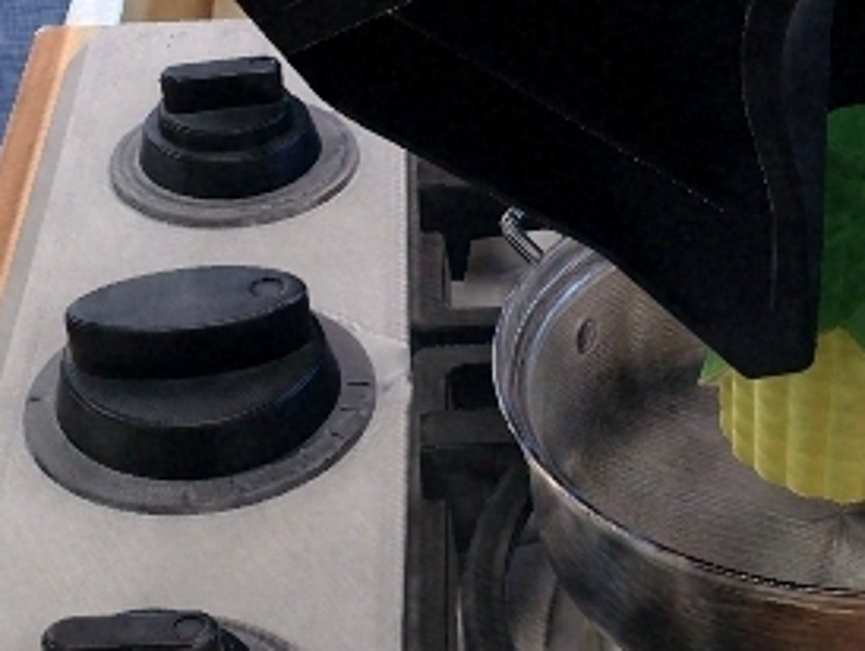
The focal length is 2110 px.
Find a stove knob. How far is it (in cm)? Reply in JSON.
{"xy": [238, 330], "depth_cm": 34.4}
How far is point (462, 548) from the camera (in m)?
0.328
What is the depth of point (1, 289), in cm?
41.0
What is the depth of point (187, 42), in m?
0.469
